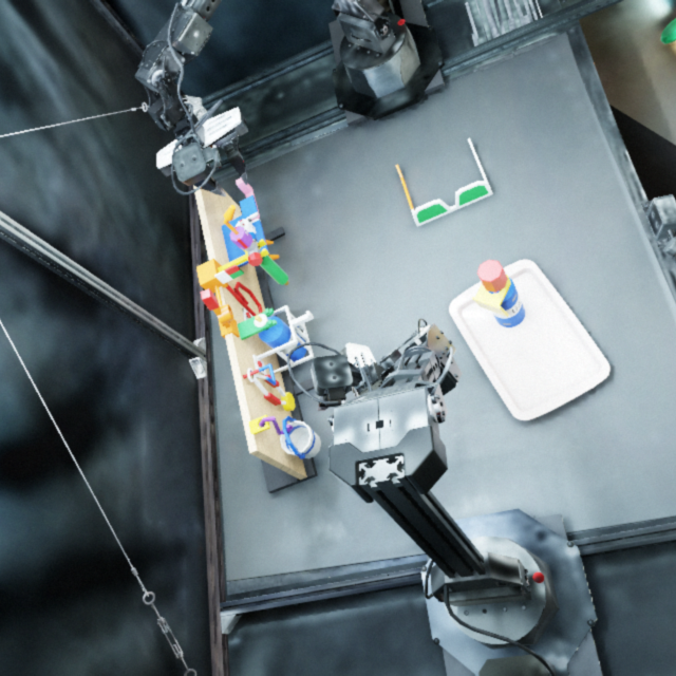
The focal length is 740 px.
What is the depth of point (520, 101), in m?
1.24
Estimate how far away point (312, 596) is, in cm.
106.5
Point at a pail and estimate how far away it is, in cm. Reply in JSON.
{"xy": [307, 438], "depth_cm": 113.3}
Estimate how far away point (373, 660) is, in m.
1.01
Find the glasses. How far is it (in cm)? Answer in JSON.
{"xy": [474, 194], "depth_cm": 119.3}
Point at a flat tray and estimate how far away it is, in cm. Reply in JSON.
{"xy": [546, 358], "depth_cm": 105.6}
